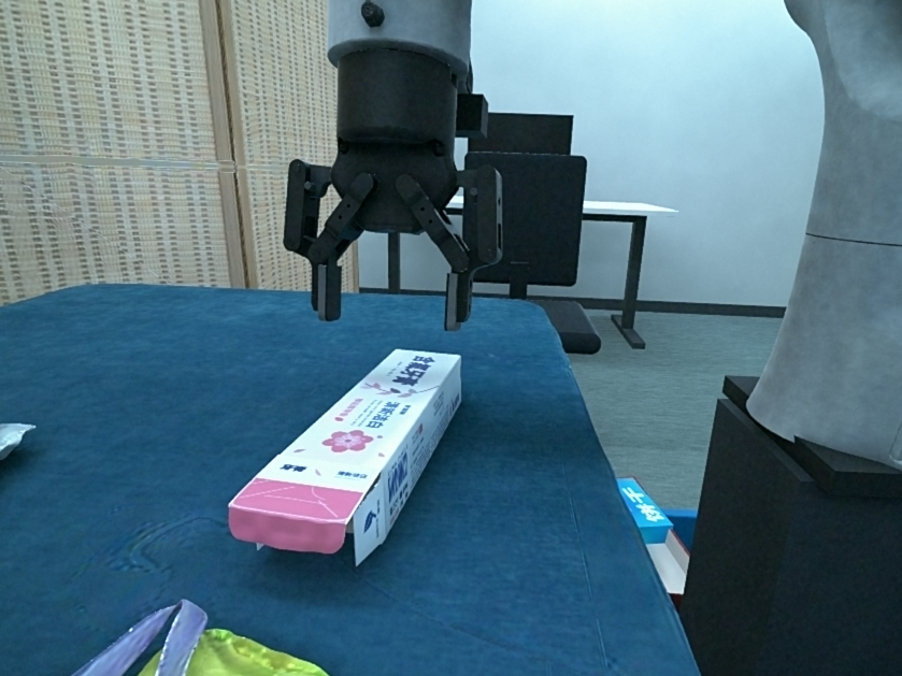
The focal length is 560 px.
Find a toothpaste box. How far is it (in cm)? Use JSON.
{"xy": [340, 494], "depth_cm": 25.2}
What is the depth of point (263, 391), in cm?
46.7
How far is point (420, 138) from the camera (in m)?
0.33
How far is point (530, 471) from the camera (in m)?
0.36
